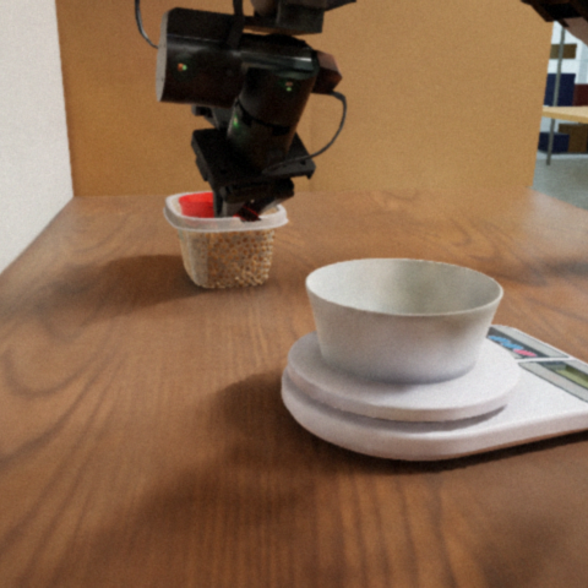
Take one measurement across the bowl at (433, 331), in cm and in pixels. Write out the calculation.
Real span ≈ 10.2 cm
Edges: (314, 322), (490, 322)
Apparent span = 490 − 314 = 176 px
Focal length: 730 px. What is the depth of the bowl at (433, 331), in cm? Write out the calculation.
Distance = focal length × real span ÷ apparent span = 730 × 10.2 ÷ 176 = 42.3 cm
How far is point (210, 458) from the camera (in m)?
0.42
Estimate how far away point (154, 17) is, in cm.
117.2
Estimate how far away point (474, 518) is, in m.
0.37
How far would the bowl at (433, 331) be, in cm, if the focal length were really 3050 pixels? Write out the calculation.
Distance = focal length × real span ÷ apparent span = 3050 × 10.2 ÷ 176 = 176.8 cm
